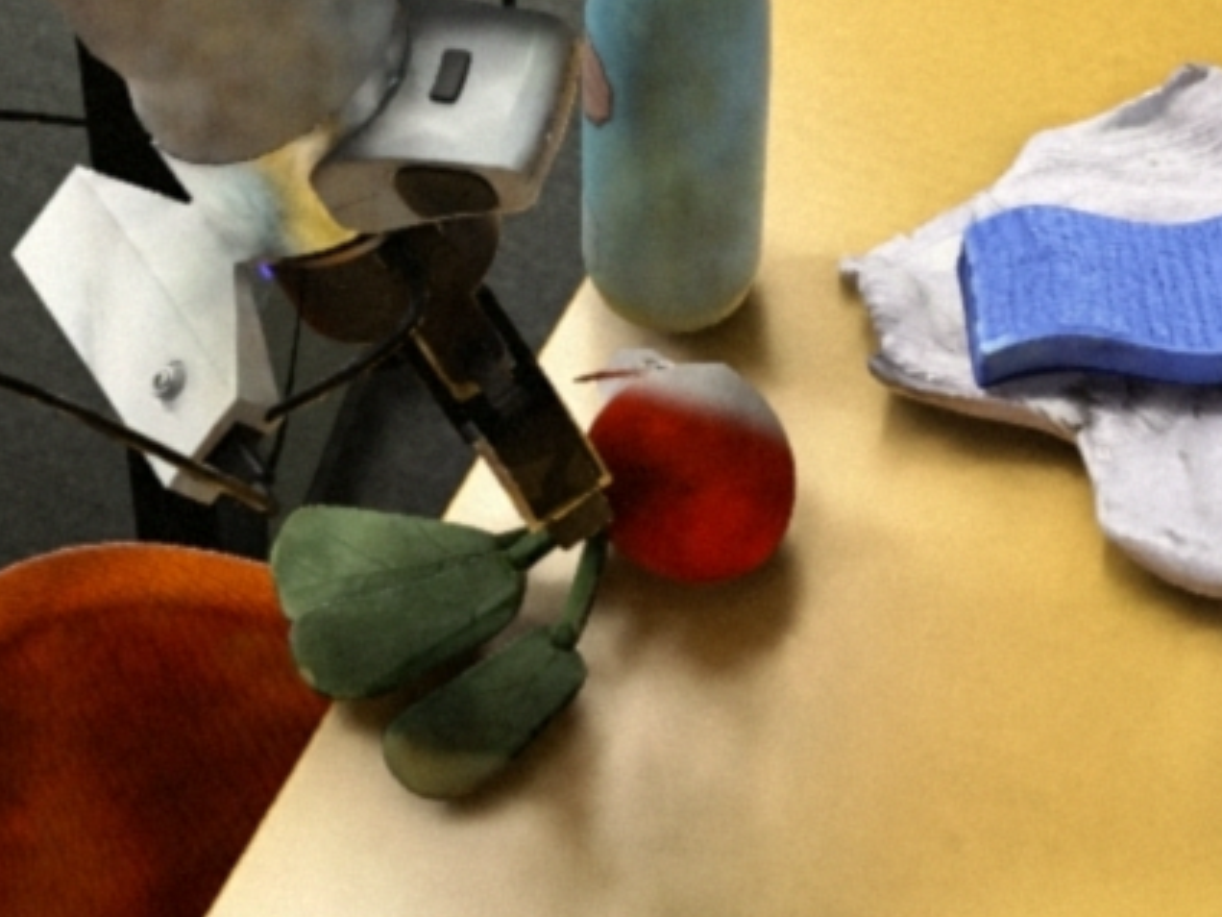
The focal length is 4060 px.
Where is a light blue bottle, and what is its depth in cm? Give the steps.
Location: (684, 73)
Edge pixels: (582, 103), (768, 103)
Size in pixels = 768 - 582 = 186 px
Actual size ≈ 6.7 cm
Depth = focal length · actual size / size in pixels = 4060 · 6.7 / 186 = 146.2 cm
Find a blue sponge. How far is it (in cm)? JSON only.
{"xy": [1168, 278], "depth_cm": 148.3}
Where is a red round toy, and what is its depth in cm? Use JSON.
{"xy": [698, 445], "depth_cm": 140.5}
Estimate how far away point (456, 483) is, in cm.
248.6
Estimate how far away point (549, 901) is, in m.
1.366
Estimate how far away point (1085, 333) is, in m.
1.466
